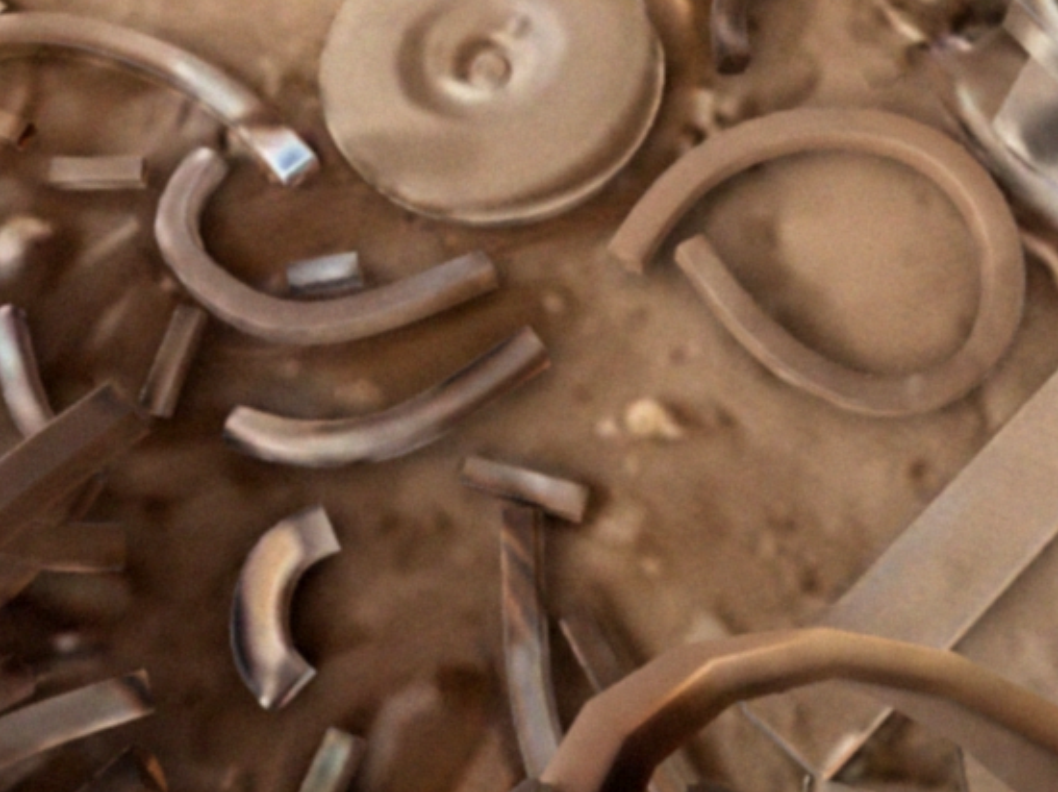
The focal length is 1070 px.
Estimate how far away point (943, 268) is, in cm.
27.8
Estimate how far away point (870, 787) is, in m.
0.243
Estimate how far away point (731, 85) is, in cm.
29.9
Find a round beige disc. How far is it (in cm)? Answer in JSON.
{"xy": [551, 41], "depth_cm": 30.0}
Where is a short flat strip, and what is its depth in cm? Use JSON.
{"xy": [945, 598], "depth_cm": 24.4}
